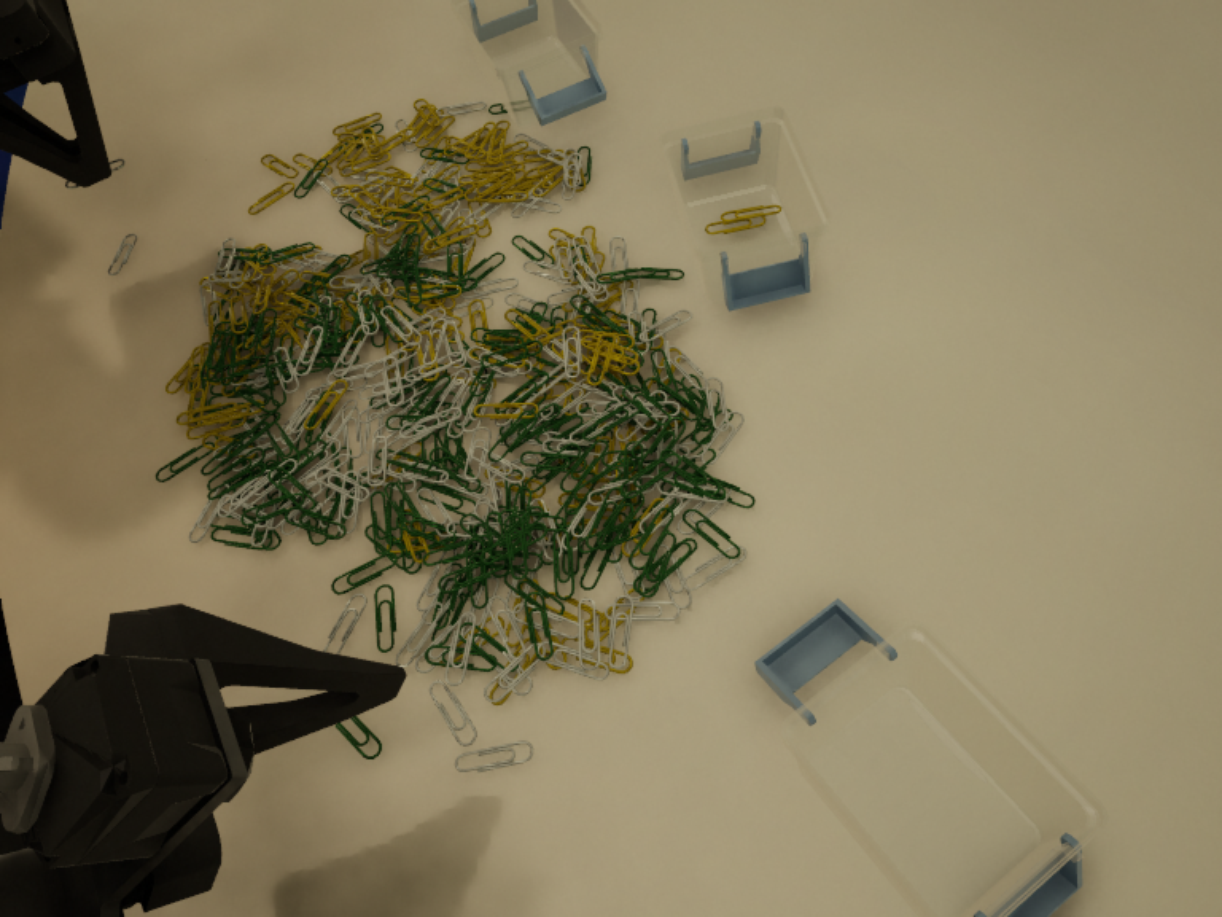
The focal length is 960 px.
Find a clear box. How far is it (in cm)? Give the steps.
Position in the image: (1022, 842)
Edges: (853, 838), (996, 697)
Apparent size = √((996 - 853)² + (838 - 697)²) = 201 px
Physical size ≈ 6.3 cm
Distance = focal length · physical size / apparent size = 960 · 6.3 / 201 = 30.1 cm
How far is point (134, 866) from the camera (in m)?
0.168
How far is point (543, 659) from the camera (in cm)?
35.9
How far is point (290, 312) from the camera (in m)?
0.467
